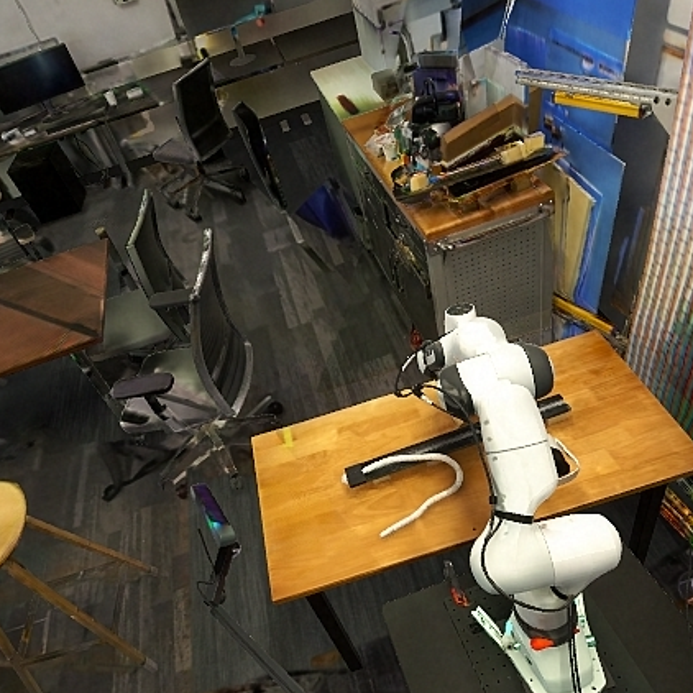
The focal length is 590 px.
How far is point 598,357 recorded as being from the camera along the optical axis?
6.110 feet

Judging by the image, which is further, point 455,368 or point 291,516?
point 291,516

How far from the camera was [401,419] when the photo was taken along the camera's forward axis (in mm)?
1848

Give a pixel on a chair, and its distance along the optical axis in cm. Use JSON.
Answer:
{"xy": [222, 375], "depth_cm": 247.5}

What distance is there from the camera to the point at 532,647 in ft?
3.493

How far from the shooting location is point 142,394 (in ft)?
7.409

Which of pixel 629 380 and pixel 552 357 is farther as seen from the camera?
pixel 552 357

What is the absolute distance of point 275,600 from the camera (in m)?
1.474

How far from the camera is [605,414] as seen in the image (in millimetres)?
1689

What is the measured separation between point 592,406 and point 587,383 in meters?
0.095

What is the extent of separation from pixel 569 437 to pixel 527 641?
693 mm

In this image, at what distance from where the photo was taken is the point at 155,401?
233.9cm

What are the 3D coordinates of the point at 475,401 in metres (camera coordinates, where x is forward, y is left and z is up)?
(1.061, -0.234, -0.100)

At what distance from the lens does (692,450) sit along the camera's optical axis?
1537mm

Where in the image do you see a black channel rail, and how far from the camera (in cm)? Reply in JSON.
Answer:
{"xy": [457, 444], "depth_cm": 165.5}

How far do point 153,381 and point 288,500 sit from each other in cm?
87.1

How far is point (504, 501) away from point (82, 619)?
1.660 m

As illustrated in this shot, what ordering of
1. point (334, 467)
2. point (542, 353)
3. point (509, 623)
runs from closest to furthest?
point (542, 353), point (509, 623), point (334, 467)

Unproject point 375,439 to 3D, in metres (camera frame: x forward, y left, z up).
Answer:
(1.811, -0.089, -0.289)
